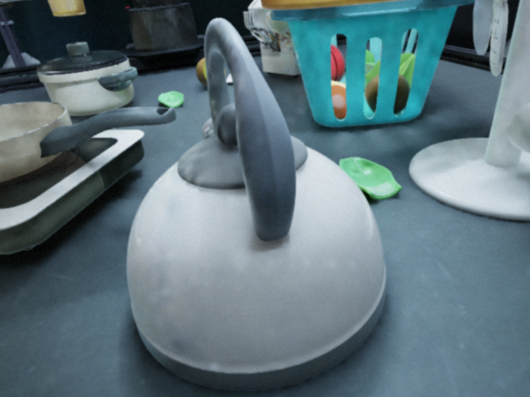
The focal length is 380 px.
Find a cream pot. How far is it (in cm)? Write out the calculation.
Location: (91, 100)
Edges: (49, 96), (131, 82)
Size in pixels = sqrt((131 - 49)^2 + (96 - 82)^2) = 83 px
Real size: about 10.6 cm
Depth = focal length * real size / size in pixels = 380 * 10.6 / 83 = 48.5 cm
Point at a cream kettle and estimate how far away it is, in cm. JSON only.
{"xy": [241, 314], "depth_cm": 13.4}
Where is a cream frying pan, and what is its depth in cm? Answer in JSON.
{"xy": [14, 146], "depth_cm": 24.1}
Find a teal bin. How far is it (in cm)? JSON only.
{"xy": [416, 5], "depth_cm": 30.4}
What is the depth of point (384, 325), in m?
0.17
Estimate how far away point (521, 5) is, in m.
0.22
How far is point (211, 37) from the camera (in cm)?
15.3
